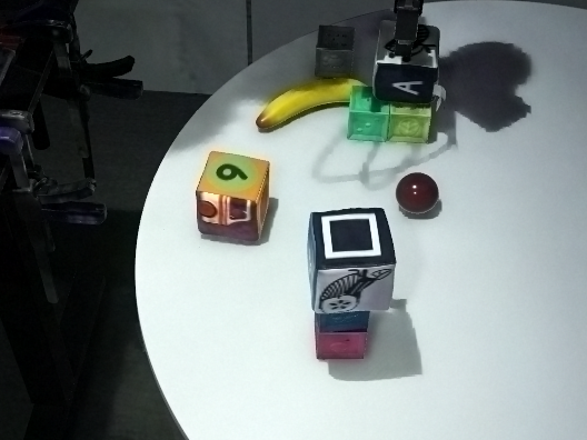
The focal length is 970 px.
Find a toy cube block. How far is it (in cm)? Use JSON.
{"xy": [226, 181], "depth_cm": 118.5}
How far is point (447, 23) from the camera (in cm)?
150.2
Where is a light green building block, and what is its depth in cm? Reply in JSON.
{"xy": [411, 127], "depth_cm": 131.1}
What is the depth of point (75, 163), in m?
2.355
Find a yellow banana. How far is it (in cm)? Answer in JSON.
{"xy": [275, 112], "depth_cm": 134.3}
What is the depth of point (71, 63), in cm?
132.3
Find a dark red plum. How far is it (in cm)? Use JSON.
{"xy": [423, 196], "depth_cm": 121.2}
